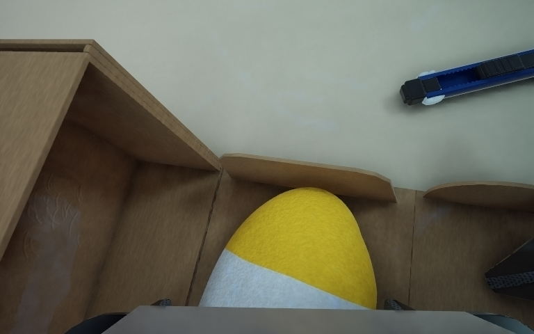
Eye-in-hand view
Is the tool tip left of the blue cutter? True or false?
True

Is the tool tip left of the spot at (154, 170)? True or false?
False

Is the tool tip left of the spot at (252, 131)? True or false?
False

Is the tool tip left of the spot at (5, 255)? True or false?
False

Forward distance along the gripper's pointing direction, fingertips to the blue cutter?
Something like 67 mm.

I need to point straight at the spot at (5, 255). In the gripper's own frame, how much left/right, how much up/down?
You'd move 103 mm left and 18 mm up.

